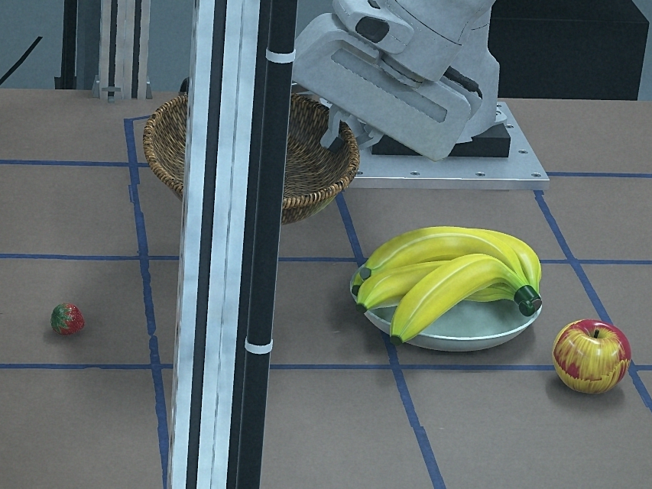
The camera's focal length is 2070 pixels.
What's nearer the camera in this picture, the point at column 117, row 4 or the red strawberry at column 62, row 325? the red strawberry at column 62, row 325
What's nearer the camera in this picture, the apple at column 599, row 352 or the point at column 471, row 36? the apple at column 599, row 352
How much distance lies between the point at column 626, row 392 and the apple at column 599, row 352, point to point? about 0.07 metres
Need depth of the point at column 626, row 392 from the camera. about 2.07 metres
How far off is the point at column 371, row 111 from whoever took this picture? about 2.09 metres
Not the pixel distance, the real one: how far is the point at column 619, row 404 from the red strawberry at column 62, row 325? about 0.56 metres
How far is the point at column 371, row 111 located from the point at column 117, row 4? about 0.62 metres
